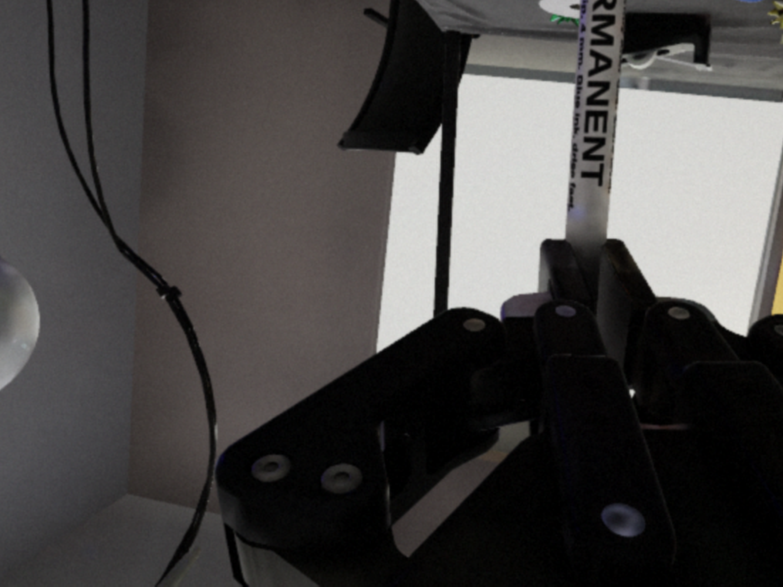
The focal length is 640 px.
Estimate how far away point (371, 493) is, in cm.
8.2
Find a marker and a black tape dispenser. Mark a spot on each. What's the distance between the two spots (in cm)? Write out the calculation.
Marker: pixel (606, 27), depth ~ 14.5 cm
Black tape dispenser: pixel (640, 34), depth ~ 86.6 cm
Difference in the image plane ~ 34.9 cm
Depth difference = 86.6 - 14.5 = 72.1 cm
Straight-line distance = sqrt(difference in the image plane**2 + depth difference**2) = sqrt(34.9**2 + 72.1**2) = 80.1 cm
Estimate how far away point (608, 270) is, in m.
0.150
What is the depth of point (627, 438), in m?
0.084
